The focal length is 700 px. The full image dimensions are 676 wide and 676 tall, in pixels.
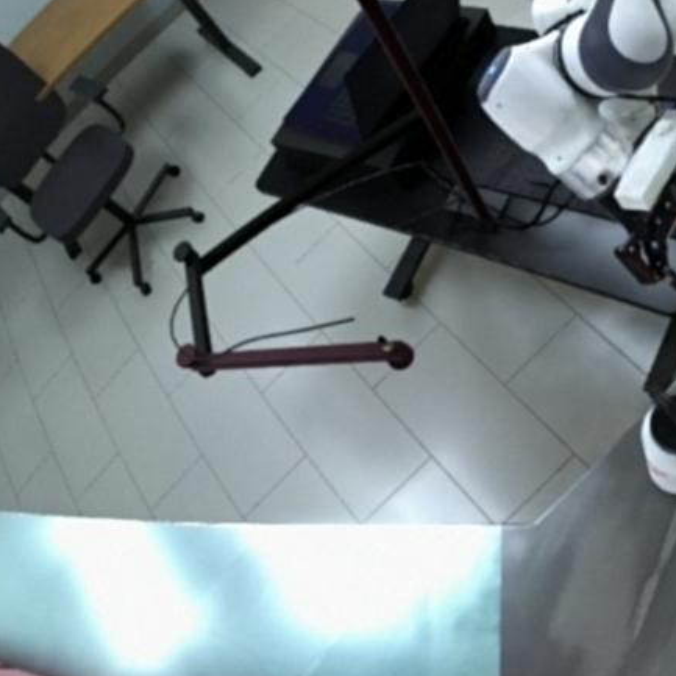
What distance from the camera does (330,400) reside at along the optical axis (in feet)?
7.387

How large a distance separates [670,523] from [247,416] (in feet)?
5.547

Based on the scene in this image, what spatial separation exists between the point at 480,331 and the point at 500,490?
500 millimetres

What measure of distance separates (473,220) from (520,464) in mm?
827

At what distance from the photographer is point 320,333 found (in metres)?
2.368

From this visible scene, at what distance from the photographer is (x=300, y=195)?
3.709 feet

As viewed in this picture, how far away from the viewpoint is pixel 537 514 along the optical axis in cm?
180.5

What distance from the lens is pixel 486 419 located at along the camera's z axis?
77.96 inches

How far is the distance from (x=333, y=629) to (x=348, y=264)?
154.2 cm

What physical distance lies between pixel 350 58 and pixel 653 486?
1.181 m

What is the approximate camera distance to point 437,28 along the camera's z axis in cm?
140.7

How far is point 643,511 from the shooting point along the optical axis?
91.1 cm

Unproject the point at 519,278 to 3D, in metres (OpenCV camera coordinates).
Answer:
(0.559, -0.187, 2.102)

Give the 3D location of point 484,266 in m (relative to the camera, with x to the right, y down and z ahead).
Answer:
(0.465, -0.231, 2.175)

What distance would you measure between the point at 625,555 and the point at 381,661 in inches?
16.32

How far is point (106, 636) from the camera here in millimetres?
1277

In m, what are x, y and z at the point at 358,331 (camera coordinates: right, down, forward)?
(0.067, -0.020, 2.301)

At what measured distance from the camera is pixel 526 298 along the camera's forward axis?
206.4cm
